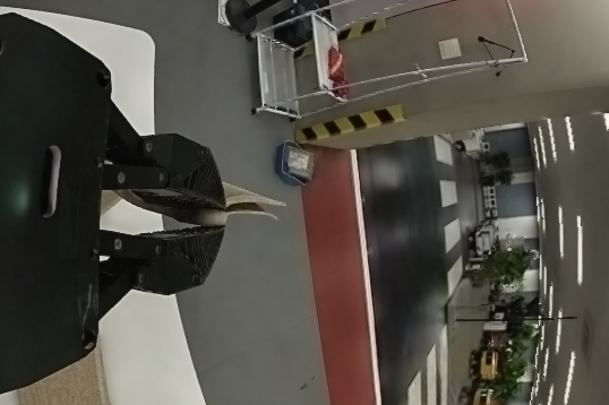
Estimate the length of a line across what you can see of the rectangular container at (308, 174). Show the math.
Physical size ≈ 19.2 cm
Edges: (294, 177), (302, 150)
Apparent size = √((302 − 294)² + (177 − 150)²) = 28 px
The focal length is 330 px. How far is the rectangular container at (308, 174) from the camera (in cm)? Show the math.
Distance = focal length × physical size ÷ apparent size = 330 × 19.2 ÷ 28 = 226.3 cm
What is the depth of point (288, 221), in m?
2.122
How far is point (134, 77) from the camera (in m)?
0.491
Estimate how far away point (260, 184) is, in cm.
192.3
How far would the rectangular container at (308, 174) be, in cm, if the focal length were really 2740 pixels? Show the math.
Distance = focal length × physical size ÷ apparent size = 2740 × 19.2 ÷ 28 = 1878.9 cm
